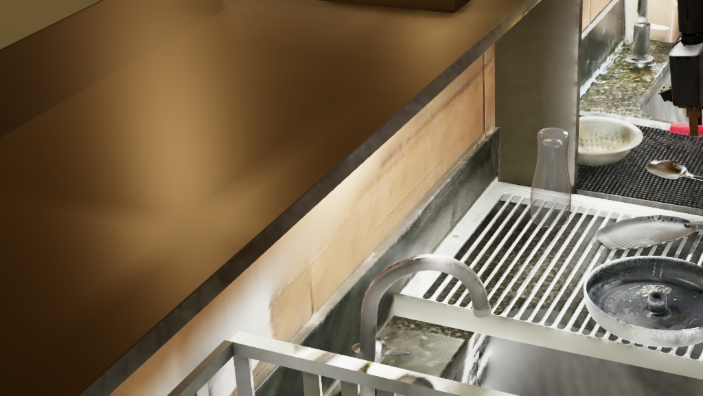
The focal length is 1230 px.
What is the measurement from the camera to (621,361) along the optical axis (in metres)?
1.529

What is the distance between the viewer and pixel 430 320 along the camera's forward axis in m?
1.634

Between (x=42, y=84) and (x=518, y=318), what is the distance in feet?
2.239

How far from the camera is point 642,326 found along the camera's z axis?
1513 millimetres

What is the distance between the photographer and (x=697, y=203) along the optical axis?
6.170 ft

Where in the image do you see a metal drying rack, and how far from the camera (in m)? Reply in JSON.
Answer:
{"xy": [516, 331], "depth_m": 1.580}

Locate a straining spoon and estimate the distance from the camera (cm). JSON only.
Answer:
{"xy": [640, 236], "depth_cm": 177.2}

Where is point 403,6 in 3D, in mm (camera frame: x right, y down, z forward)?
(60, -223, 1439)

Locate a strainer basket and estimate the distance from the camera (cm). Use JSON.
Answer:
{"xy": [601, 142], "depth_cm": 207.8}

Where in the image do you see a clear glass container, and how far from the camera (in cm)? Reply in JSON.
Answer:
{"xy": [552, 192], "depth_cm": 178.8}

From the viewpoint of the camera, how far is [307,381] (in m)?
1.188

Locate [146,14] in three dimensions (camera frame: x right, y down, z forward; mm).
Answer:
(-245, -219, 1475)

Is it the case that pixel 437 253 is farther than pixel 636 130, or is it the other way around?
pixel 636 130

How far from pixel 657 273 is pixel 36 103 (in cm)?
87.2

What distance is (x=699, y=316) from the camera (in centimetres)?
158.3

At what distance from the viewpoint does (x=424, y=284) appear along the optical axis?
168.3 cm

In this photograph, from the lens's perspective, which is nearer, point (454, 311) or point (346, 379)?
point (346, 379)

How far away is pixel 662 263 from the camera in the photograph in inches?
65.55

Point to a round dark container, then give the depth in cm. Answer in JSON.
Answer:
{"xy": [643, 299], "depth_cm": 162.5}

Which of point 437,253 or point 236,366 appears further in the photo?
point 437,253

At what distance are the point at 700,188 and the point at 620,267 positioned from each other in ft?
1.093

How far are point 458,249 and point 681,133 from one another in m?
0.551
